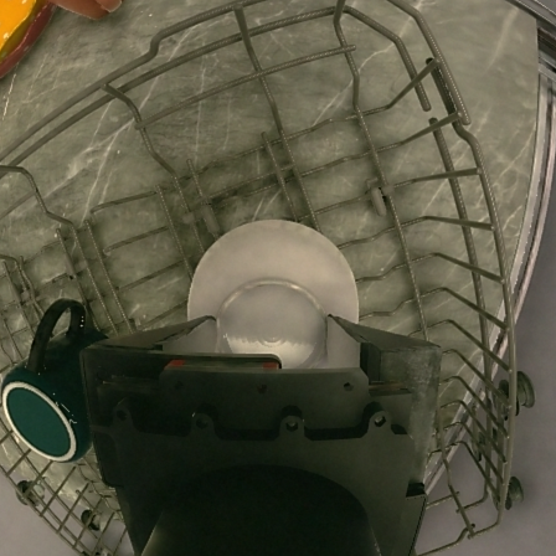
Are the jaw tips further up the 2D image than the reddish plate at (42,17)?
No
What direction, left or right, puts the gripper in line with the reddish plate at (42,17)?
Left
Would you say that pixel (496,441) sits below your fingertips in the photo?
Yes
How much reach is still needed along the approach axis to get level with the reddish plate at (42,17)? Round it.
2 centimetres
